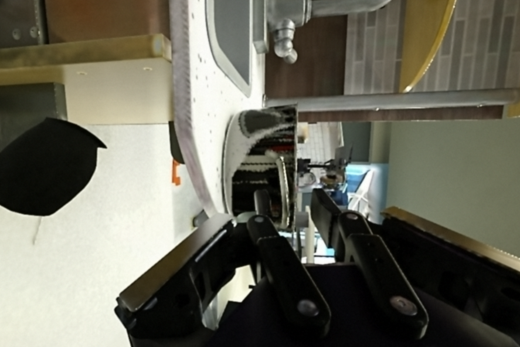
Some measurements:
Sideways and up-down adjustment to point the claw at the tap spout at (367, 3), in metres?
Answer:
Right by 0.132 metres, up by 0.172 metres
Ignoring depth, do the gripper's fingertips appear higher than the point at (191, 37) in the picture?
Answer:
No
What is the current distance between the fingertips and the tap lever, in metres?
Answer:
0.280 metres
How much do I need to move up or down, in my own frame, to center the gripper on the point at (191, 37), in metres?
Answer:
Up by 0.098 metres
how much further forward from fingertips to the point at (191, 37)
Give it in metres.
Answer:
0.010 metres
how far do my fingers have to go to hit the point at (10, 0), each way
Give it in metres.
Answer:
Left by 0.181 metres, up by 0.123 metres, forward by 0.040 metres
